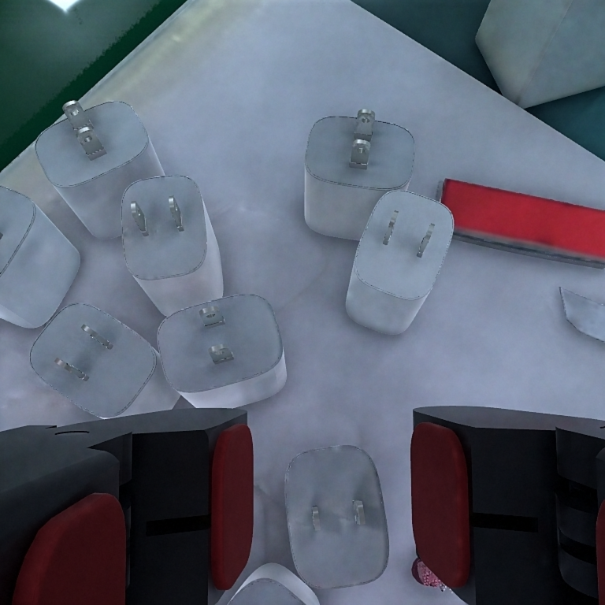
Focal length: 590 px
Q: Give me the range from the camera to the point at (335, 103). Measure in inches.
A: 11.1 inches
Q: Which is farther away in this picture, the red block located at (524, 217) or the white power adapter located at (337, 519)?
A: The red block
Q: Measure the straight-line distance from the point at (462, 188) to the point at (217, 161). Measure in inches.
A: 4.4 inches
